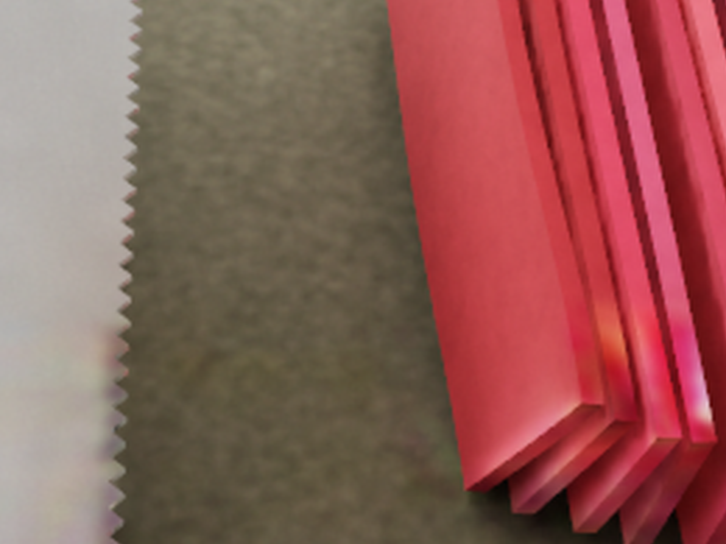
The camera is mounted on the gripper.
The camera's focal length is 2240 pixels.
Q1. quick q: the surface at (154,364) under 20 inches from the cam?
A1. Yes.

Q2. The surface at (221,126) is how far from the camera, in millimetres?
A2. Depth: 348 millimetres.

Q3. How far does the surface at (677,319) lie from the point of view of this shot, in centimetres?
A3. Roughly 27.9 centimetres.

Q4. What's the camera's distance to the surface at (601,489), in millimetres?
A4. Estimated at 290 millimetres.

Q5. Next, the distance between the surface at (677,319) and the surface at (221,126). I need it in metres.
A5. About 0.096 metres apart.

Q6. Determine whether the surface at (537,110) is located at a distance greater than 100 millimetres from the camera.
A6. Yes.

